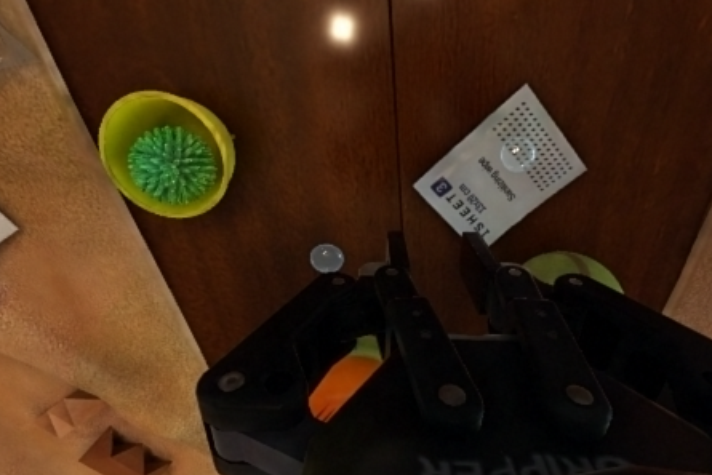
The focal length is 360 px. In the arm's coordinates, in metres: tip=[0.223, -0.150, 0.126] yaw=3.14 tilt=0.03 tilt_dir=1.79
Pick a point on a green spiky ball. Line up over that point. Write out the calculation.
Green spiky ball: pixel (170, 162)
Where the gripper would land: (416, 208)
Error right in the image ≈ -0.126 m
Error up in the image ≈ 0.035 m
Image right, in the arm's axes = (cos(yaw), sin(yaw)) = (cos(3.14), sin(3.14)) = (-1.000, 0.002)
Image up, in the arm's axes = (-sin(yaw), cos(yaw)) = (-0.002, -1.000)
Move = error right × image right + error up × image up = -0.126 × (-1.000, 0.002) + 0.035 × (-0.002, -1.000) = (0.126, -0.035) m
Target = tip + move = (0.223, -0.150) + (0.126, -0.035) = (0.349, -0.185) m
Distance to move = √(0.126² + (-0.035)²) = 0.131 m
Lined up already (within 0.02 m)? 0.131 ≥ 0.02, so no
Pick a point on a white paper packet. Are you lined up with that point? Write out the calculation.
White paper packet: pixel (472, 205)
Where the gripper would land: (416, 208)
Error right in the image ≈ 0.033 m
Error up in the image ≈ 0.004 m
Image right, in the arm's axes = (cos(yaw), sin(yaw)) = (cos(3.14), sin(3.14)) = (-1.000, 0.002)
Image up, in the arm's axes = (-sin(yaw), cos(yaw)) = (-0.002, -1.000)
Move = error right × image right + error up × image up = 0.033 × (-1.000, 0.002) + 0.004 × (-0.002, -1.000) = (-0.033, -0.004) m
Target = tip + move = (0.223, -0.150) + (-0.033, -0.004) = (0.190, -0.154) m
Distance to move = √((-0.033)² + (-0.004)²) = 0.033 m
Lined up (within 0.02 m)? 0.033 ≥ 0.02, so no
